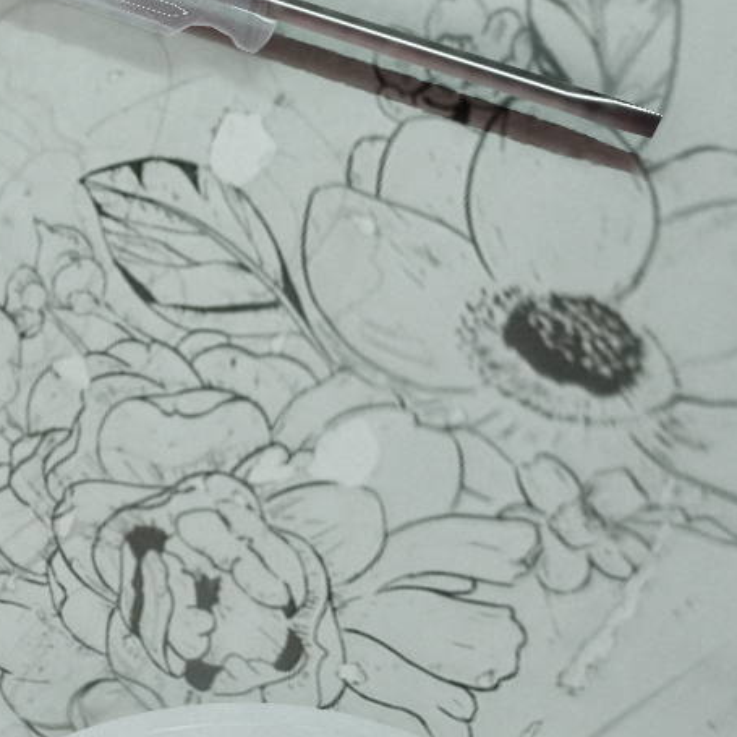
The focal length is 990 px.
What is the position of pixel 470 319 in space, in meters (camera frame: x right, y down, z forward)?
(0.017, -0.008, 0.175)

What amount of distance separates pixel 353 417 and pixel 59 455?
0.194ft

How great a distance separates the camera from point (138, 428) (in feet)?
0.61

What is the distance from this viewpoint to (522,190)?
173mm

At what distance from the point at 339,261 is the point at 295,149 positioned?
0.81 inches

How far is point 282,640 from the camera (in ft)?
0.60

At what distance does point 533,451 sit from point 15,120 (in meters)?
0.11

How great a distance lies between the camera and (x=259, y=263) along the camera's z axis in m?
0.18

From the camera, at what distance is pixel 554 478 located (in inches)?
6.88

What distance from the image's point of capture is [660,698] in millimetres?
174

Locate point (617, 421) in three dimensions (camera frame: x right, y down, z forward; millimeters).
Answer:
(40, 10, 173)

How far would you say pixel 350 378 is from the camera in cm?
17.9

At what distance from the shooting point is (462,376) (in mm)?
176

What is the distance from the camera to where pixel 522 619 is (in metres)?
0.18

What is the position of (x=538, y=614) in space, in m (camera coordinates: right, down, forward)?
(0.029, 0.044, 0.176)
